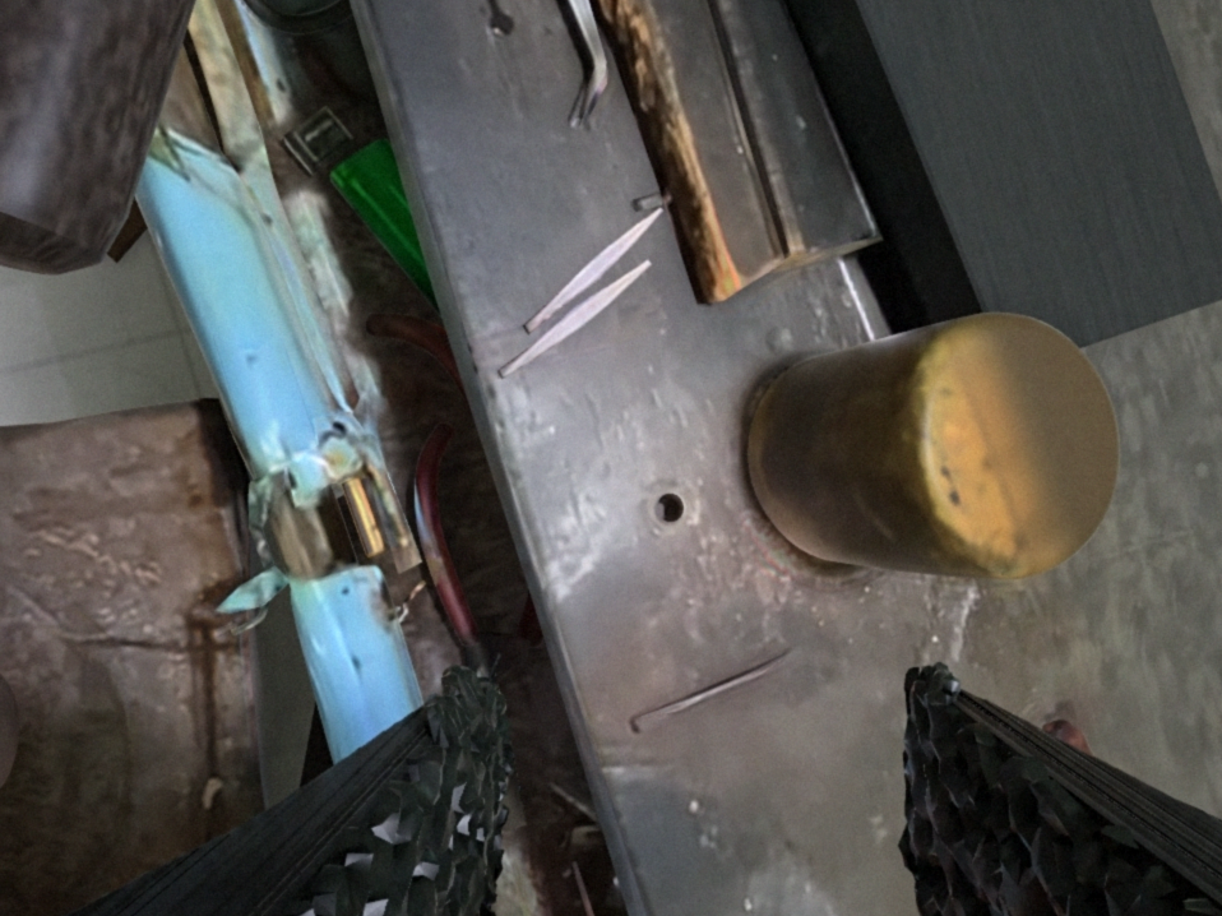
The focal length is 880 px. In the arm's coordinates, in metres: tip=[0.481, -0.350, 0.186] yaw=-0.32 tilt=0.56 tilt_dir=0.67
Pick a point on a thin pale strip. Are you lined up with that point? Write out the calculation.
Thin pale strip: at (601, 297)
Going straight down, the gripper lands at: (462, 592)
Offset right in the image ≈ 0.025 m
Offset up in the image ≈ 0.080 m
Image right, in the arm's axes = (cos(yaw), sin(yaw)) = (cos(-0.32), sin(-0.32)) = (0.949, -0.315)
Image up, in the arm's axes = (-sin(yaw), cos(yaw)) = (0.315, 0.949)
Move = offset right × image right + offset up × image up = 0.025 × (0.949, -0.315) + 0.080 × (0.315, 0.949) = (0.049, 0.068) m
Goal = tip + move = (0.481, -0.350) + (0.049, 0.068) = (0.530, -0.282) m
Length of the move = √(0.049² + 0.068²) = 0.084 m
Lined up (within 0.02 m)? 0.084 ≥ 0.02, so no
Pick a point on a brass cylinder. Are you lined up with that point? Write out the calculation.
Brass cylinder: at (984, 439)
Going straight down, the gripper lands at: (462, 592)
Offset right in the image ≈ 0.084 m
Offset up in the image ≈ 0.038 m
Image right, in the arm's axes = (cos(yaw), sin(yaw)) = (cos(-0.32), sin(-0.32)) = (0.949, -0.315)
Image up, in the arm's axes = (-sin(yaw), cos(yaw)) = (0.315, 0.949)
Move = offset right × image right + offset up × image up = 0.084 × (0.949, -0.315) + 0.038 × (0.315, 0.949) = (0.092, 0.010) m
Goal = tip + move = (0.481, -0.350) + (0.092, 0.010) = (0.573, -0.340) m
Length of the move = √(0.092² + 0.010²) = 0.093 m
Lined up (within 0.02 m)? 0.093 ≥ 0.02, so no
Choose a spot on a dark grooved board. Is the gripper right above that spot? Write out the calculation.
Dark grooved board: at (783, 100)
Going straight down, the gripper lands at: (462, 592)
Offset right in the image ≈ 0.069 m
Offset up in the image ≈ 0.132 m
Image right, in the arm's axes = (cos(yaw), sin(yaw)) = (cos(-0.32), sin(-0.32)) = (0.949, -0.315)
Image up, in the arm's axes = (-sin(yaw), cos(yaw)) = (0.315, 0.949)
Move = offset right × image right + offset up × image up = 0.069 × (0.949, -0.315) + 0.132 × (0.315, 0.949) = (0.107, 0.104) m
Goal = tip + move = (0.481, -0.350) + (0.107, 0.104) = (0.588, -0.246) m
Length of the move = √(0.107² + 0.104²) = 0.149 m
Lined up (within 0.02 m)? 0.149 ≥ 0.02, so no
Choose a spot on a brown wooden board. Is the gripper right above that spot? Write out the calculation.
Brown wooden board: at (698, 171)
Going straight down, the gripper lands at: (462, 592)
Offset right in the image ≈ 0.046 m
Offset up in the image ≈ 0.111 m
Image right, in the arm's axes = (cos(yaw), sin(yaw)) = (cos(-0.32), sin(-0.32)) = (0.949, -0.315)
Image up, in the arm's axes = (-sin(yaw), cos(yaw)) = (0.315, 0.949)
Move = offset right × image right + offset up × image up = 0.046 × (0.949, -0.315) + 0.111 × (0.315, 0.949) = (0.079, 0.091) m
Goal = tip + move = (0.481, -0.350) + (0.079, 0.091) = (0.560, -0.259) m
Length of the move = √(0.079² + 0.091²) = 0.121 m
Lined up (within 0.02 m)? 0.121 ≥ 0.02, so no
